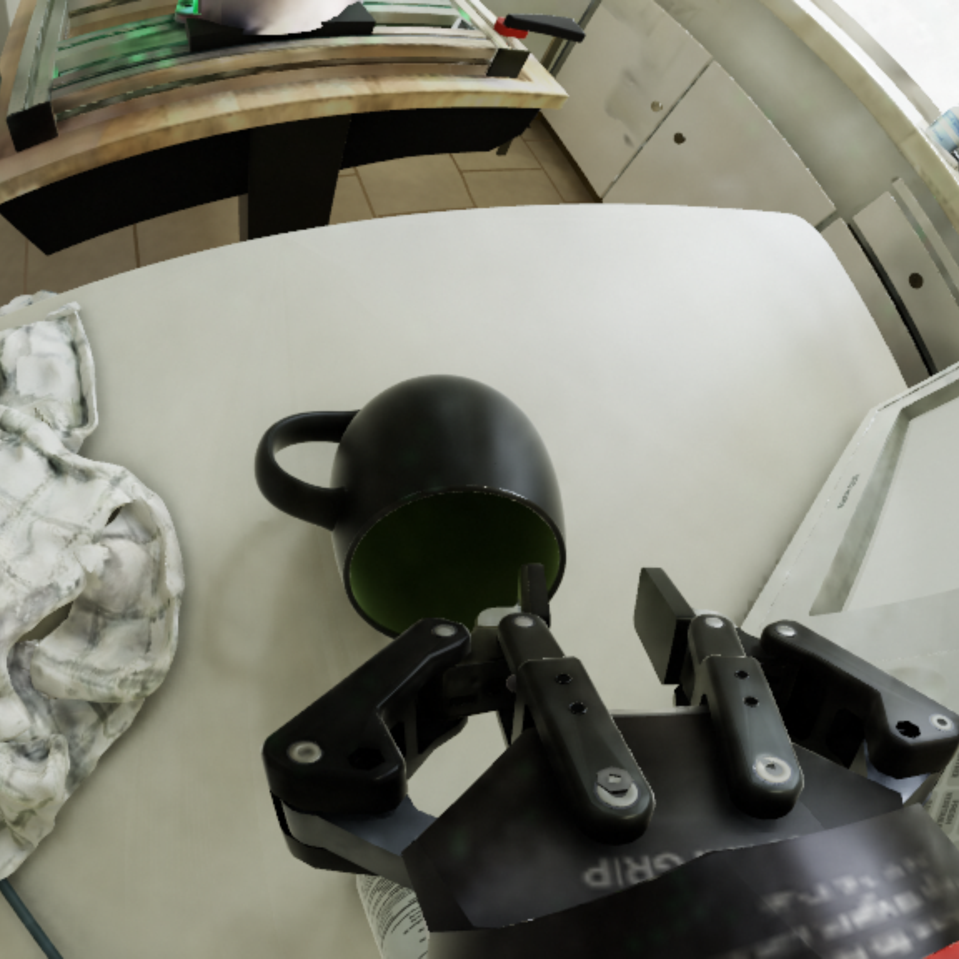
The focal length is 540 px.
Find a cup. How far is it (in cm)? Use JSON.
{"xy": [428, 520], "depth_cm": 30.0}
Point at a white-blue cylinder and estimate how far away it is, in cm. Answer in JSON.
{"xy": [956, 120], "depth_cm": 65.5}
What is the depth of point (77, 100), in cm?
25.5
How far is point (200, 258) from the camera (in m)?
0.297
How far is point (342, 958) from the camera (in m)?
0.204
